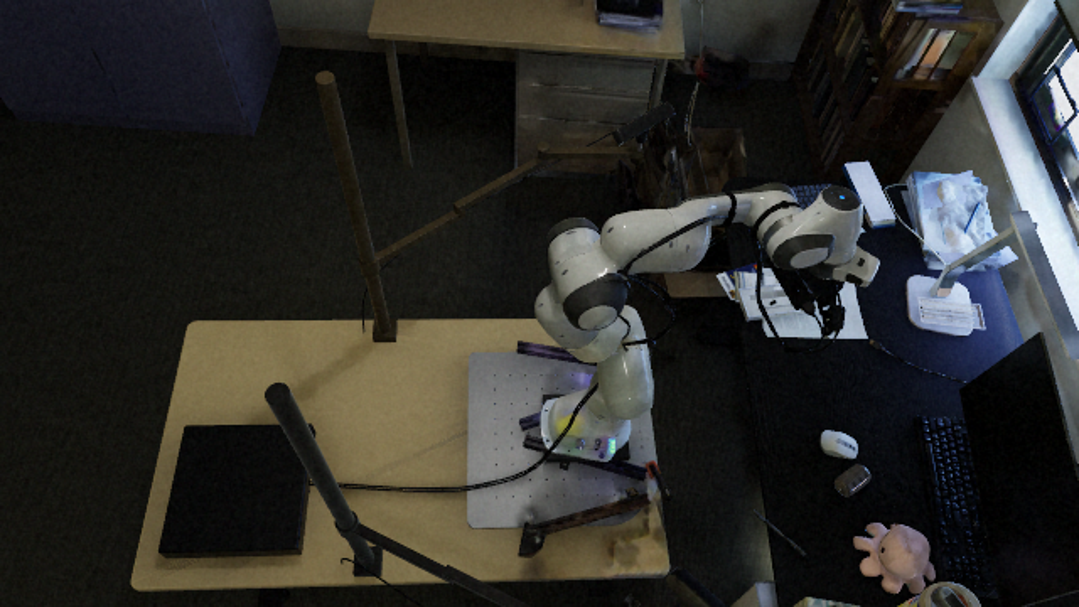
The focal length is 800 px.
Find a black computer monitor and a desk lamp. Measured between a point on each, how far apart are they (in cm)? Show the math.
Black computer monitor: at (1039, 533), depth ≈ 166.5 cm
Desk lamp: at (1051, 289), depth ≈ 187.2 cm
Gap across the image ≈ 53.8 cm
Depth gap = 187.2 - 166.5 = 20.7 cm
Total distance = √(gap across the image² + depth gap²) = √(53.8² + 20.7²) = 57.6 cm
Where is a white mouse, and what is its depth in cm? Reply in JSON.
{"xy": [828, 444], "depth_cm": 199.9}
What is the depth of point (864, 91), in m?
3.018
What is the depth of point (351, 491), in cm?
188.2
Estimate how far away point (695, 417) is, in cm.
284.4
